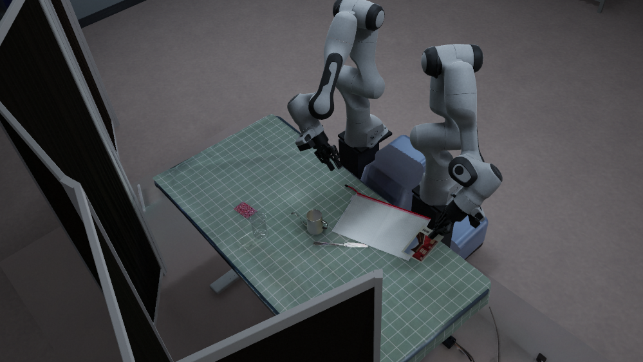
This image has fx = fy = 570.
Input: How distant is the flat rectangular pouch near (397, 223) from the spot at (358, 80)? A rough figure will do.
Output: 0.6 m
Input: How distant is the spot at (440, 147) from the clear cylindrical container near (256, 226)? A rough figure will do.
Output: 0.8 m
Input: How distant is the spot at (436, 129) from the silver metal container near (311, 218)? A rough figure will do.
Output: 0.6 m
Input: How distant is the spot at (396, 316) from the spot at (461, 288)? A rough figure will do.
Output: 0.3 m
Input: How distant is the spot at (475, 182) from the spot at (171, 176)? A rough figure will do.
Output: 1.4 m
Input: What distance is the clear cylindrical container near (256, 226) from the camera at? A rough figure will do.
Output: 2.3 m
